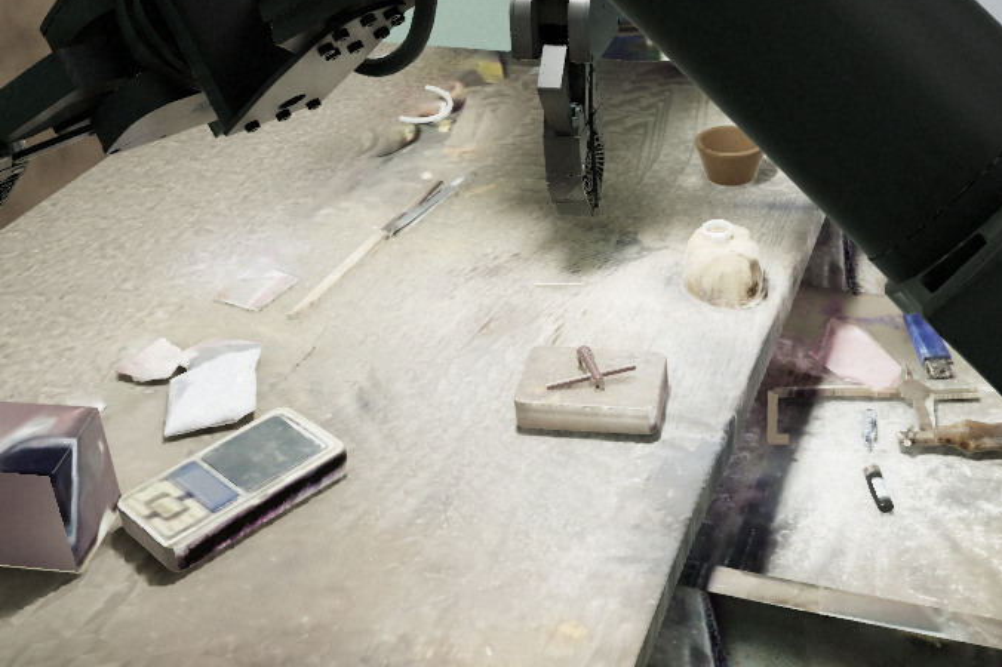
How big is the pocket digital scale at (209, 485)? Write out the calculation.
True size ≈ 11.9 cm
Edge pixels: (138, 542), (324, 430)
Size in the image = sqrt((324 - 138)^2 + (542 - 430)^2) = 217 px
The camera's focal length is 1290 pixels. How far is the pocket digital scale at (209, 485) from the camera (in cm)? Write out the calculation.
Distance from the camera = focal length * true size / size in the image = 1290 * 11.9 / 217 = 70.7 cm
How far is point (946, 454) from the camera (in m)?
0.902
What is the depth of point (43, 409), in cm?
69.7
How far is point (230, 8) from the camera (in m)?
0.450
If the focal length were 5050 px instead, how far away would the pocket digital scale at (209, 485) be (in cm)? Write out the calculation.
Distance from the camera = focal length * true size / size in the image = 5050 * 11.9 / 217 = 276.9 cm
